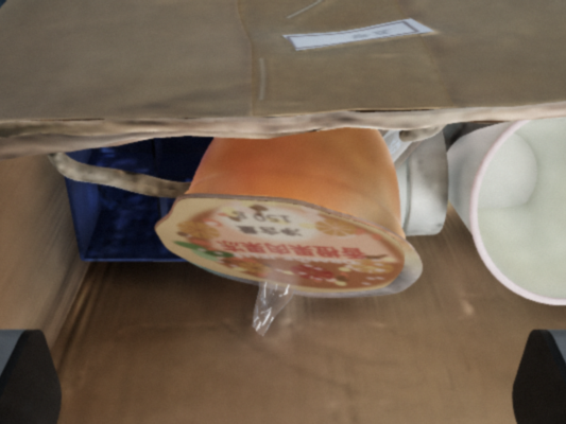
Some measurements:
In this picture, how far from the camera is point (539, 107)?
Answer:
about 12.4cm
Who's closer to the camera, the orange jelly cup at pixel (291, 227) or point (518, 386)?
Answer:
point (518, 386)
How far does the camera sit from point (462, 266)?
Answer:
about 27.2cm
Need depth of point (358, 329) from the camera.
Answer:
about 24.6cm
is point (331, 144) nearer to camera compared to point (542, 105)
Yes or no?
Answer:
no
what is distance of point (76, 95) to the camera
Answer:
about 12.9cm
